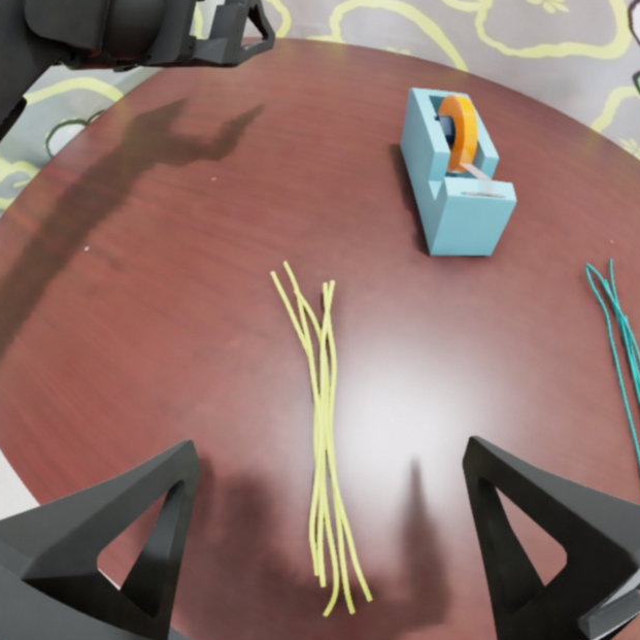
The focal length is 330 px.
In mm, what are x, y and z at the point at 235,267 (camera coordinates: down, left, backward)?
(-32, 52, -199)

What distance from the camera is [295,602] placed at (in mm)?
120

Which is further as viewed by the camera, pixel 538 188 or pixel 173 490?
pixel 538 188

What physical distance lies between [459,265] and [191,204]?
19.3 centimetres

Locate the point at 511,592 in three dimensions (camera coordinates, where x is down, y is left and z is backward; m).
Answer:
(0.080, -0.056, -0.063)

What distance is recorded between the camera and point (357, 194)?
0.221 m

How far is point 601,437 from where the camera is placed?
5.57 inches

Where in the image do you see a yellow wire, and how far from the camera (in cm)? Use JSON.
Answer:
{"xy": [305, 327], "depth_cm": 17.5}

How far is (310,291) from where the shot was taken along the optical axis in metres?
0.189

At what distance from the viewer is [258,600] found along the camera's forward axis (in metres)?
0.120

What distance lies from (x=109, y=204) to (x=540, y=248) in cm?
34.4

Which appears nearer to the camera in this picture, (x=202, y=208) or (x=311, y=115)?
(x=202, y=208)

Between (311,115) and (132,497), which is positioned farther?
(311,115)

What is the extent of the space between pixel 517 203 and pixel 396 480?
8.56 inches

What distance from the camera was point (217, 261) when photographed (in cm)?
20.1

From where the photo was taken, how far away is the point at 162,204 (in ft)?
0.748

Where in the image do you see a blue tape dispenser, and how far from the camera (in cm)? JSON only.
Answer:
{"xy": [483, 203], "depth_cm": 15.7}

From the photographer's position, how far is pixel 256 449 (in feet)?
0.504

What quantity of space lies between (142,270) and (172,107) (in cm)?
23.5
